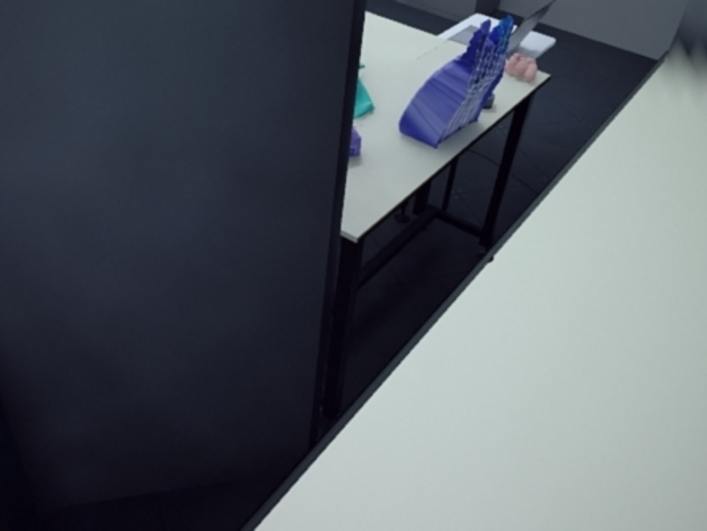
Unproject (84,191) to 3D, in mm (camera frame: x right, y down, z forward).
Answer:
(-489, -134, 1279)

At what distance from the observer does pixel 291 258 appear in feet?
4.924

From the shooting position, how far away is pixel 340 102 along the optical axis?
1.288 metres

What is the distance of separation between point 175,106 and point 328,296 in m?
0.587

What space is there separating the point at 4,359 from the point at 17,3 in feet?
2.537

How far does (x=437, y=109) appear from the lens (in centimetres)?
188.6

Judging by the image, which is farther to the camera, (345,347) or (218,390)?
(345,347)

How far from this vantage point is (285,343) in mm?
1669

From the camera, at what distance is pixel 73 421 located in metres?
1.667

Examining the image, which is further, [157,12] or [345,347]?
[345,347]

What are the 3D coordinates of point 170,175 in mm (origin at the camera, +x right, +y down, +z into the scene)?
(-338, -165, 1300)

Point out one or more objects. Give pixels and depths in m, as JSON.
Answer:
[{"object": "laptop", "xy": [531, 23], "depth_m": 2.831}, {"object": "pink cloth", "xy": [527, 65], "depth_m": 2.348}, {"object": "large purple tissue package", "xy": [429, 121], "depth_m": 1.921}]

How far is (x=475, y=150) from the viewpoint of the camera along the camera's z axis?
3533 millimetres

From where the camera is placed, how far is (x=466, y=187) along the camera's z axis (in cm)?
326.3

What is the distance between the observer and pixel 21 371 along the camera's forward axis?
59.99 inches

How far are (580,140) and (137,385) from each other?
9.364 ft

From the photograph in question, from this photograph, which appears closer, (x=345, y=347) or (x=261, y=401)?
(x=261, y=401)

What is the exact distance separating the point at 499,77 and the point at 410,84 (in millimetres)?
357
